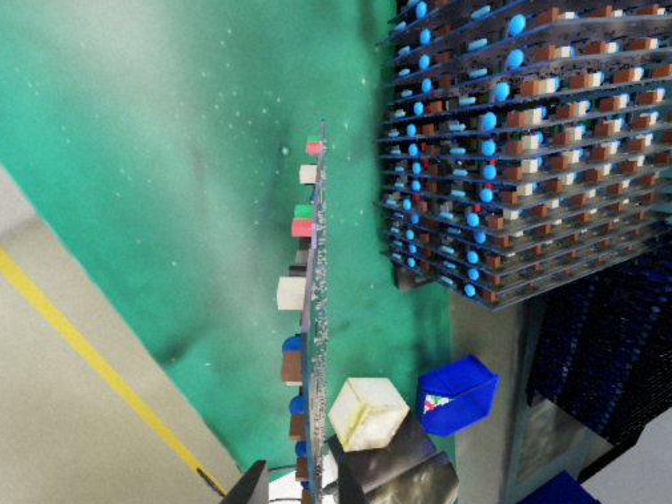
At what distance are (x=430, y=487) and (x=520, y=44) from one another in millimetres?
549

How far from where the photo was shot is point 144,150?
0.907 ft

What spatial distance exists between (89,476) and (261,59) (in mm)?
1685

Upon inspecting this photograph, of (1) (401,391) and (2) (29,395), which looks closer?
(1) (401,391)

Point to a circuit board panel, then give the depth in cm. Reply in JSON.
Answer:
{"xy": [308, 291], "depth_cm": 9.3}

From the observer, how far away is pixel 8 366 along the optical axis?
1.00 metres

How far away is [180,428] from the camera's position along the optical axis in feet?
4.51

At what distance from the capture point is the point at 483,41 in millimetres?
206

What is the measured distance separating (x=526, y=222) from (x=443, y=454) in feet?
1.47

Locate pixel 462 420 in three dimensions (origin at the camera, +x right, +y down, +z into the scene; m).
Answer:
(0.225, 0.301, 0.612)

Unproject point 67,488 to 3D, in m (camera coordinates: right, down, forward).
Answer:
(-1.011, 0.890, 1.283)

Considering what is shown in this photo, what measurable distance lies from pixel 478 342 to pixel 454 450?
33.0cm

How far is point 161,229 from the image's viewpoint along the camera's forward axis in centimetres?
30.9

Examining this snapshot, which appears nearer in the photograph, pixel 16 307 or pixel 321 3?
pixel 321 3

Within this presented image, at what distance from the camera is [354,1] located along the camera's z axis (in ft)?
0.95

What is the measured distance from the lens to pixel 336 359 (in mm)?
480

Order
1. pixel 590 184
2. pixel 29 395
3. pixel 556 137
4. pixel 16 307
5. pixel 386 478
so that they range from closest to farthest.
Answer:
1. pixel 556 137
2. pixel 590 184
3. pixel 386 478
4. pixel 16 307
5. pixel 29 395

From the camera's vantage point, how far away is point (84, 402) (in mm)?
1153

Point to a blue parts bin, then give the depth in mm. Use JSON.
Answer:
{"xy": [445, 418], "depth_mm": 618}
